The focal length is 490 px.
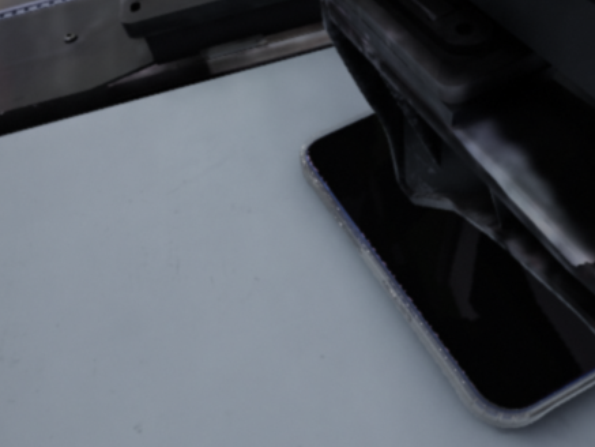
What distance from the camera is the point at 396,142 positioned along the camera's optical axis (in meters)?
0.156

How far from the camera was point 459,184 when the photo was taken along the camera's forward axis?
133mm

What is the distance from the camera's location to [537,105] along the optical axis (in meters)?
0.082

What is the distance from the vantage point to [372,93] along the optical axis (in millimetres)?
136

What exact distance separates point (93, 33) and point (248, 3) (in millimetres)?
125

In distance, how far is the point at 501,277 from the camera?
17.8 centimetres

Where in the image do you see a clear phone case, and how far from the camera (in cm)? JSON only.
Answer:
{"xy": [400, 299], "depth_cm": 17.8}

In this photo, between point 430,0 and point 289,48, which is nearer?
point 430,0

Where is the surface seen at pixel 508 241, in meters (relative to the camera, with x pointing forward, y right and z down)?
(0.089, 0.039, 0.003)

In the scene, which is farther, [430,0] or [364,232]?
[364,232]

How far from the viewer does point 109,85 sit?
0.316 meters

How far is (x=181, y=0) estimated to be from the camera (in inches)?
11.82

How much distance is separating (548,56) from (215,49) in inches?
10.65

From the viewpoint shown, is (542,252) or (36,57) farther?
(36,57)

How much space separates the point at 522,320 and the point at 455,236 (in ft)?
0.135

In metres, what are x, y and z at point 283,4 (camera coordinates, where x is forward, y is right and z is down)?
(0.304, -0.008, -0.129)

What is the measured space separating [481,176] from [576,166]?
0.013 metres

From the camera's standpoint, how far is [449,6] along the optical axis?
0.090m
